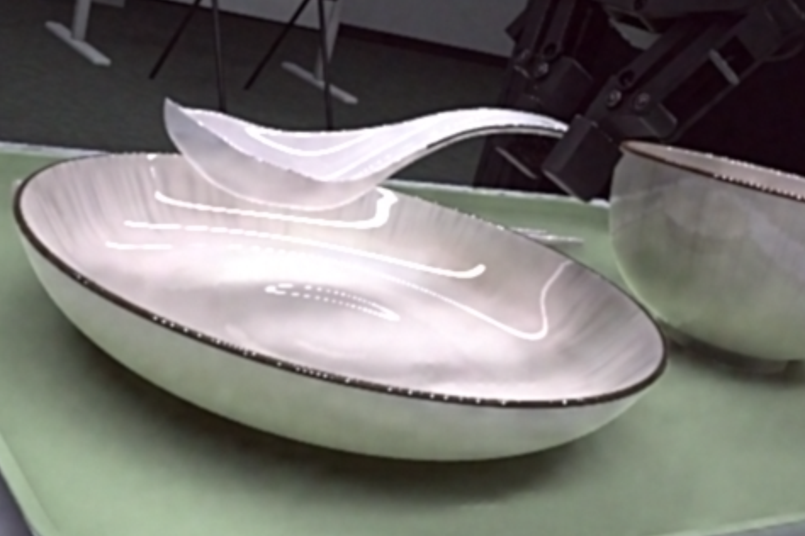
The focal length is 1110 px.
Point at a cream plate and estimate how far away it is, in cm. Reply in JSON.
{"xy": [442, 299], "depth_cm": 36.7}
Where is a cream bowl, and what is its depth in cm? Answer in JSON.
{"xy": [714, 285], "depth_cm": 37.6}
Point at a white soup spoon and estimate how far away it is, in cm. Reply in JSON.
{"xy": [298, 158], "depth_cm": 29.7}
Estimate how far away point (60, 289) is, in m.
0.250
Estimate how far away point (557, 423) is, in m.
0.247
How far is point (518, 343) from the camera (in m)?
0.345
